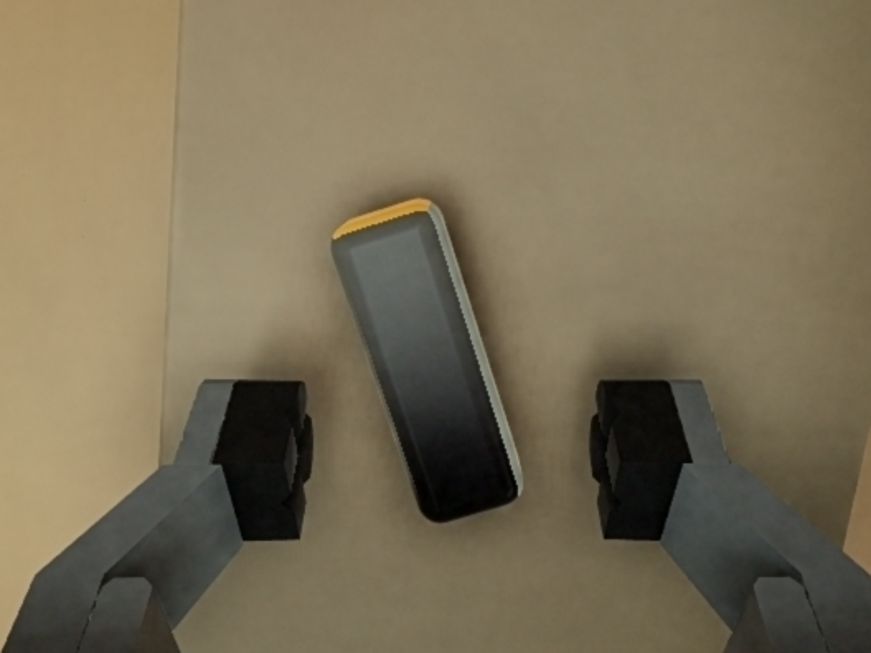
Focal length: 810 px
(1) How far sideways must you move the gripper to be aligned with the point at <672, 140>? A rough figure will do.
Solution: 4 cm right
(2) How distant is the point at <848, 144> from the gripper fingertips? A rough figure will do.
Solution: 8 cm
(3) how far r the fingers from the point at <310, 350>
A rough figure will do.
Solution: 3 cm
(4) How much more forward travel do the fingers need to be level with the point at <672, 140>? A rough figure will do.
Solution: 4 cm
